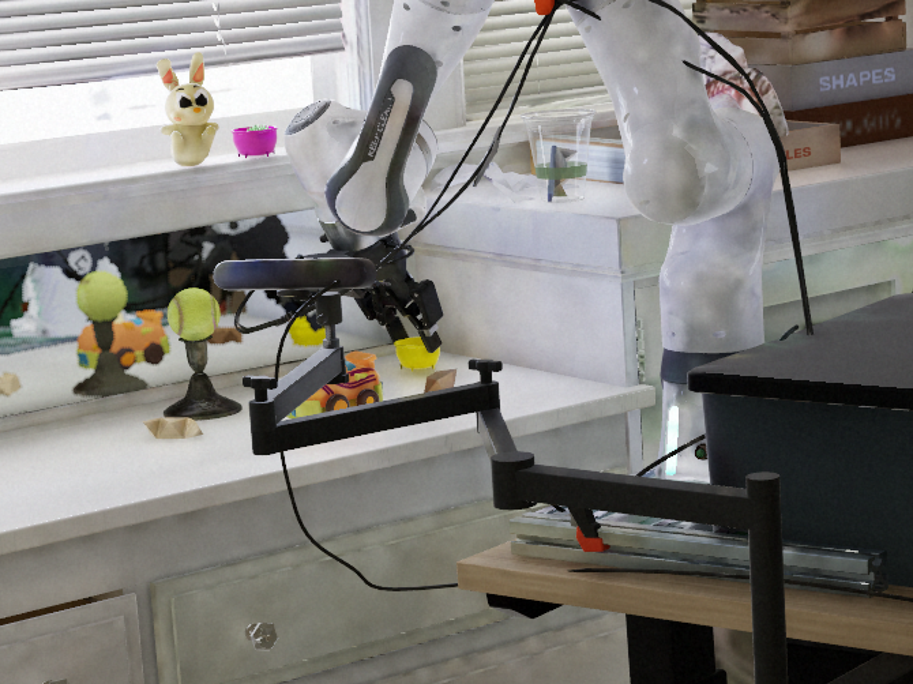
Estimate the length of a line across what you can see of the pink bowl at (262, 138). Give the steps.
Real span ≈ 5.2 cm
Opposite edges: (234, 143), (276, 140)
Apparent span = √((276 - 234)² + (143 - 140)²) = 42 px
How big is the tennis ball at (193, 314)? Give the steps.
Real span ≈ 6.3 cm
Opposite edges: (175, 295), (212, 333)
Apparent span = √((212 - 175)² + (333 - 295)²) = 53 px
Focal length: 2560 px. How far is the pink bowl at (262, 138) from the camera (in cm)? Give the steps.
Depth = focal length · real span / apparent span = 2560 · 5.2 / 42 = 317.0 cm
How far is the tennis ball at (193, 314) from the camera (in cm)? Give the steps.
Depth = focal length · real span / apparent span = 2560 · 6.3 / 53 = 304.3 cm
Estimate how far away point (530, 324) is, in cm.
322.3
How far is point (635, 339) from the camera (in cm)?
308.7
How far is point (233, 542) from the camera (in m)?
2.77
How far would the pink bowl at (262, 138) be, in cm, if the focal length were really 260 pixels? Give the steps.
Depth = focal length · real span / apparent span = 260 · 5.2 / 42 = 32.2 cm
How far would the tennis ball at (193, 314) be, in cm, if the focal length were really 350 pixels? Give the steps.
Depth = focal length · real span / apparent span = 350 · 6.3 / 53 = 41.6 cm
